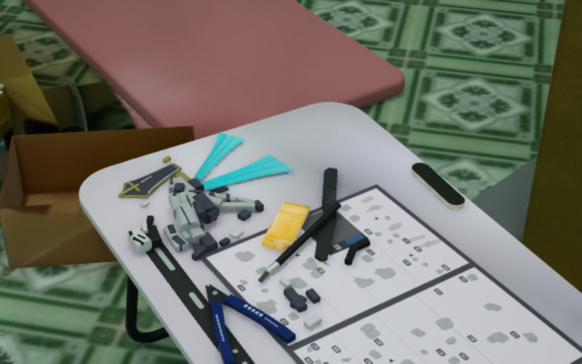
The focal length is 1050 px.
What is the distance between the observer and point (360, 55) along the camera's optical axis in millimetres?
2140

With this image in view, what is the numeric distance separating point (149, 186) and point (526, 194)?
71.6cm

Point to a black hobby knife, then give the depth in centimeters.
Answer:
[323, 217], 126.5 centimeters

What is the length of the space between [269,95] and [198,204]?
768 millimetres

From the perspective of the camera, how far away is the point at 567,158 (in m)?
1.459

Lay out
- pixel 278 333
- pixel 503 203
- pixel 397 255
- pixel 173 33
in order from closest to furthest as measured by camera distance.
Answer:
pixel 278 333 → pixel 397 255 → pixel 503 203 → pixel 173 33

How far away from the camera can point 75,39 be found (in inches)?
86.07

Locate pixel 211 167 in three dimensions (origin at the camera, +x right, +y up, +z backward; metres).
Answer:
(-0.104, 0.018, -1.371)

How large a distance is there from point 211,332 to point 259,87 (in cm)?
96.7

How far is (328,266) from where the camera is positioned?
121.2 cm

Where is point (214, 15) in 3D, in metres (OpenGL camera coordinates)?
(-0.167, 0.363, -2.283)

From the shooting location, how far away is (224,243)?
1.239m

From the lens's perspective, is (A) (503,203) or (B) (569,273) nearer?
(B) (569,273)

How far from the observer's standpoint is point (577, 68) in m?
1.386

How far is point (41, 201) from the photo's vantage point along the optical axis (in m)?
1.771

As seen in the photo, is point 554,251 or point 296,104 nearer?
point 554,251

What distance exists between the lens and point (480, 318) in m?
1.142

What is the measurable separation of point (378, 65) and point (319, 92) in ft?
0.540

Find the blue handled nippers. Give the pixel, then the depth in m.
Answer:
(285, 335), 1.105 m
